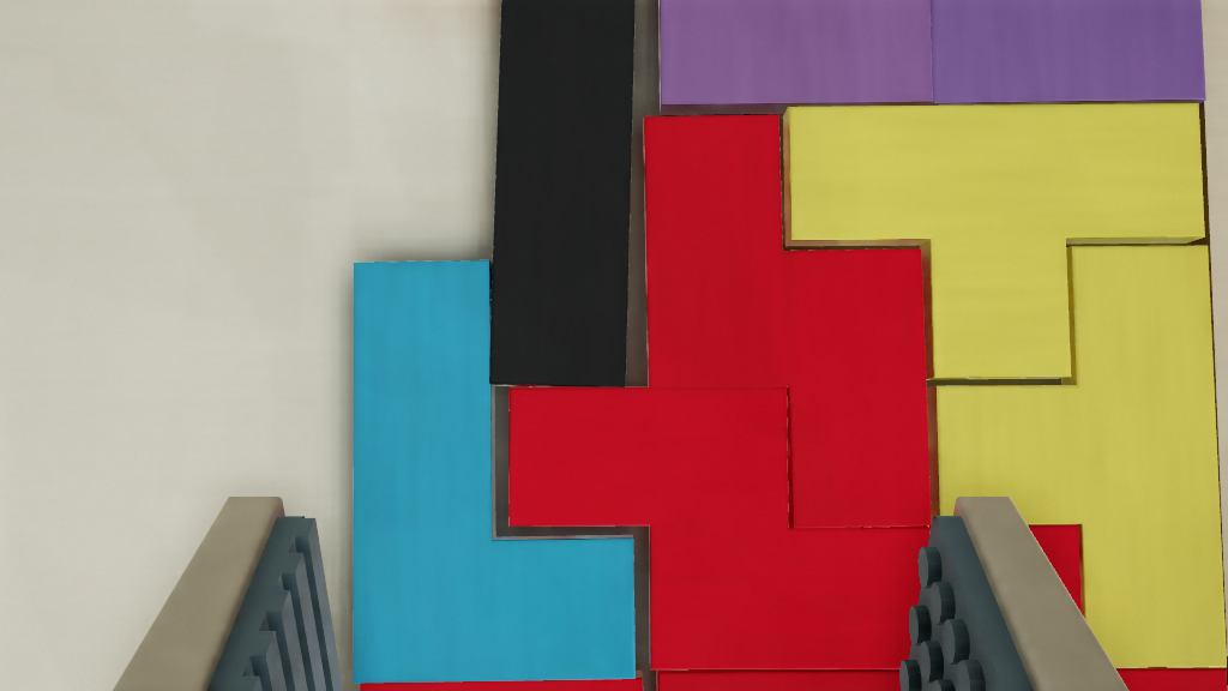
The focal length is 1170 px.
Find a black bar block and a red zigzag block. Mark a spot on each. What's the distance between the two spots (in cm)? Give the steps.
Black bar block: at (554, 108), depth ≈ 12.8 cm
Red zigzag block: at (868, 580), depth ≈ 12.4 cm
Gap across the image ≈ 6.1 cm
Depth gap = 12.8 - 12.4 = 0.4 cm
Total distance = √(gap across the image² + depth gap²) = √(6.1² + 0.4²) = 6.1 cm
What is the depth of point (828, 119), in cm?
12.7
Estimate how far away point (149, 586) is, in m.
0.128
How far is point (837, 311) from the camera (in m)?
0.126
